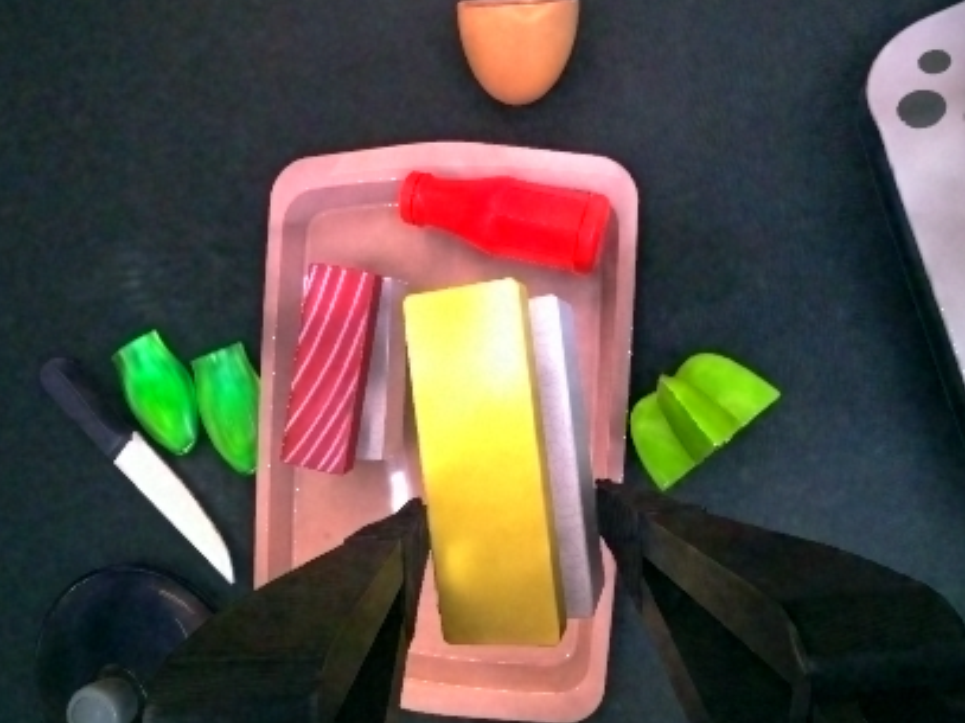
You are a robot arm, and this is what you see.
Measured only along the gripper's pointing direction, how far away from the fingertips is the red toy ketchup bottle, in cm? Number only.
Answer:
9.5
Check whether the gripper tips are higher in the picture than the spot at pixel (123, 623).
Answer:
yes
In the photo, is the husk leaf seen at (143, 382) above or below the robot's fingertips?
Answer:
above
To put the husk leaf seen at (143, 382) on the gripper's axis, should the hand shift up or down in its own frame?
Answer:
down
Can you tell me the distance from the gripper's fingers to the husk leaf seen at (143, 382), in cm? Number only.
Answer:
20.3
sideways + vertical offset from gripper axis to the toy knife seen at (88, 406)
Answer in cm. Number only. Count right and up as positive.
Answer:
(-18.0, -3.5)
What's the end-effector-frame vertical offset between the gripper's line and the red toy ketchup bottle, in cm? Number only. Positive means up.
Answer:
5.3
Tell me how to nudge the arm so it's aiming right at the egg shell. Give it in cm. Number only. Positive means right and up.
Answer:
(1.5, 10.9)
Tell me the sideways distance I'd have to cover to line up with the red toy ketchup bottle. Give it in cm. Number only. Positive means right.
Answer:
0.7
